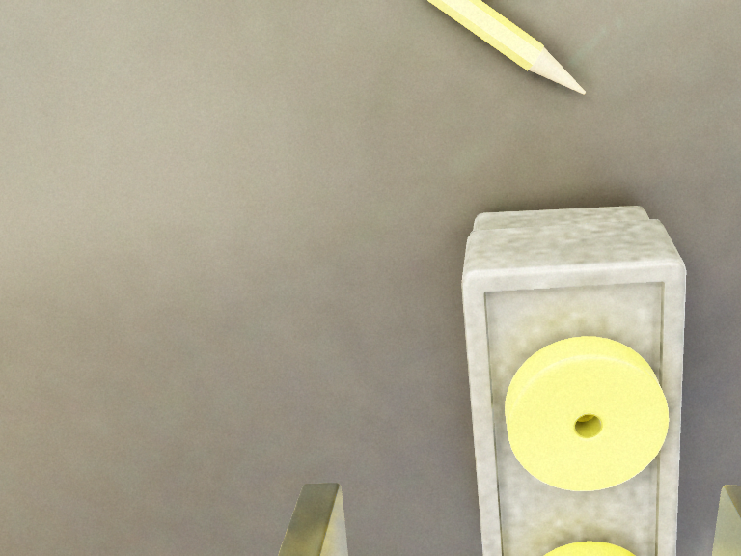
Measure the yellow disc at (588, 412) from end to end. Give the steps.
True size ≈ 3.5 cm
Edge pixels: (507, 431), (664, 396)
Size in the image = sqrt((664 - 507)^2 + (431 - 396)^2) = 161 px
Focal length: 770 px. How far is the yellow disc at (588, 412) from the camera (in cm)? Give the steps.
Distance = focal length * true size / size in the image = 770 * 3.5 / 161 = 16.7 cm
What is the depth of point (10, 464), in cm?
25.4
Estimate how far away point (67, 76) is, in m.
0.21
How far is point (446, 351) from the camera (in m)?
0.24
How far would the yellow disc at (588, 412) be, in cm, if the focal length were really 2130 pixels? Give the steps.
Distance = focal length * true size / size in the image = 2130 * 3.5 / 161 = 46.3 cm
